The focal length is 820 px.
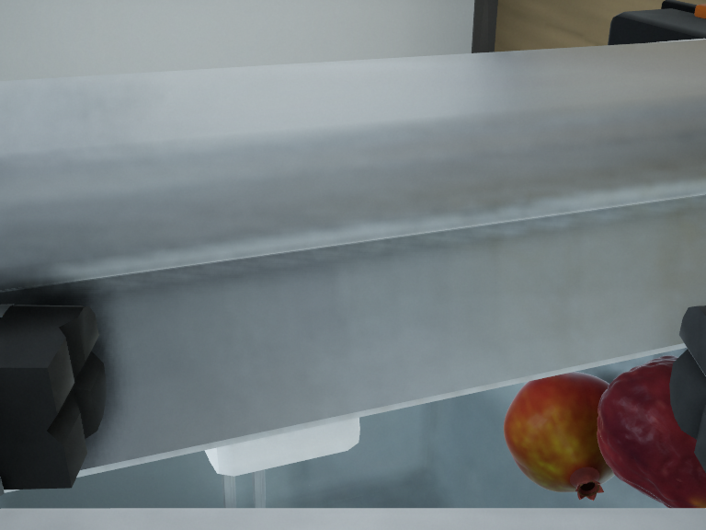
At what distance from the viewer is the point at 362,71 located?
0.739 feet

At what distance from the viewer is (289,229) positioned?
0.108 m

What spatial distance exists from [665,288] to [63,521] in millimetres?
126

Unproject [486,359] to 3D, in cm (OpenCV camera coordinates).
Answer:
(2.3, 1.7, 14.4)

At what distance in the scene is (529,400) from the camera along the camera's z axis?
47.5 centimetres

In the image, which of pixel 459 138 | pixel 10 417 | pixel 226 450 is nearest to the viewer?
pixel 10 417

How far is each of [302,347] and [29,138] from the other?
0.168 ft

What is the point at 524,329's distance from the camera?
14.5 centimetres

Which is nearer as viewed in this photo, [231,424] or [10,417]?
[10,417]

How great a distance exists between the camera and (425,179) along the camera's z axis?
114mm

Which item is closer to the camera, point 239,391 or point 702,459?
point 702,459

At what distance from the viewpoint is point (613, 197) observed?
0.411ft

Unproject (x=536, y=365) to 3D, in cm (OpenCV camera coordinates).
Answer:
(3.3, 1.8, 14.8)

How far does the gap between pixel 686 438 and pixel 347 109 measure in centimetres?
30.7

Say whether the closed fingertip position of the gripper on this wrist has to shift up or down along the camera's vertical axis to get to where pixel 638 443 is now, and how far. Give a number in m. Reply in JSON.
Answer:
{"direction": "down", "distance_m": 0.073}

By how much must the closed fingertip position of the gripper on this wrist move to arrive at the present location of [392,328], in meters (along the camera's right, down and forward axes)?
(0.002, 0.000, 0.023)

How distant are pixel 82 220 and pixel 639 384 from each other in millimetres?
350

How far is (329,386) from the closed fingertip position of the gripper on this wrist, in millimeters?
25

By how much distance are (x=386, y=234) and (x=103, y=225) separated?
0.038 m

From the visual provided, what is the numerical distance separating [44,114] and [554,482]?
39.8cm

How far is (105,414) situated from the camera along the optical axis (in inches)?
4.80

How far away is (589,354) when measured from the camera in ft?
0.498

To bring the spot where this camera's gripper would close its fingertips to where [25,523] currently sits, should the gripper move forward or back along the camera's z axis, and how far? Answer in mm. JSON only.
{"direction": "back", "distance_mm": 54}

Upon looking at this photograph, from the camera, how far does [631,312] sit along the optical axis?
0.503 feet

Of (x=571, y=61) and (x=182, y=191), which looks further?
(x=571, y=61)

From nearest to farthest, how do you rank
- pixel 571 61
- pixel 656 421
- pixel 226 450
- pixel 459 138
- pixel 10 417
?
pixel 10 417
pixel 459 138
pixel 226 450
pixel 571 61
pixel 656 421

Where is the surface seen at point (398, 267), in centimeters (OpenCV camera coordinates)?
(0.7, 0.0, 13.4)
